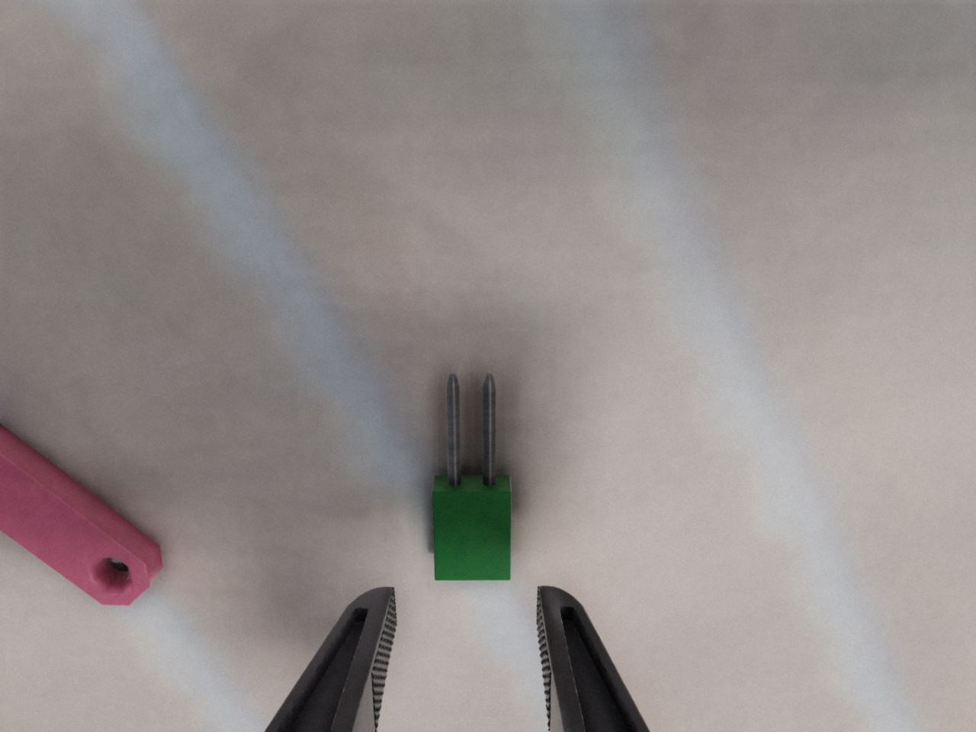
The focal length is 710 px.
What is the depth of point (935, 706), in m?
0.20
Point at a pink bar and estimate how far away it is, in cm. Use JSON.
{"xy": [46, 508], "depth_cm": 16.2}
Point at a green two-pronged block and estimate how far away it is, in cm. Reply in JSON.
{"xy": [456, 505], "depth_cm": 16.2}
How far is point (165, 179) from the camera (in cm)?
14.5
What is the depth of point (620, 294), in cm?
15.5
